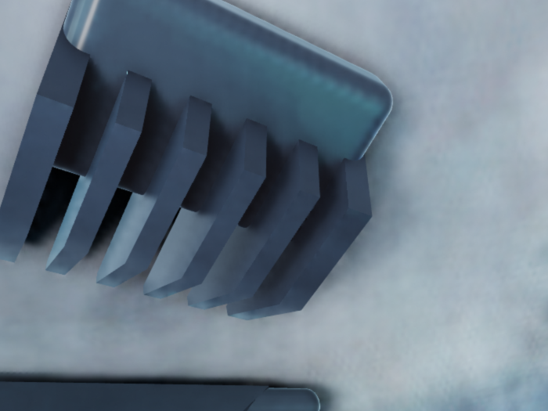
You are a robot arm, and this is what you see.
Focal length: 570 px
The distance from the camera to the black clipper guard at pixel column 116, row 81 comes out to 57 mm.
The distance from the camera to the spot at column 512, row 95 comes out to 78 mm.
The distance from the camera to the spot at column 48, row 355 comes out to 87 mm.
The distance from the camera to the spot at column 524, row 134 comes out to 82 mm.
The distance from the camera to the spot at column 235, row 225 comes out to 61 mm.
The distance from the camera to the spot at column 466, row 330 comes out to 102 mm.
Looking through the camera, the spot at column 158, row 257 is about 77 mm away.
The z-distance from the camera to the spot at column 444, row 272 is 93 mm.
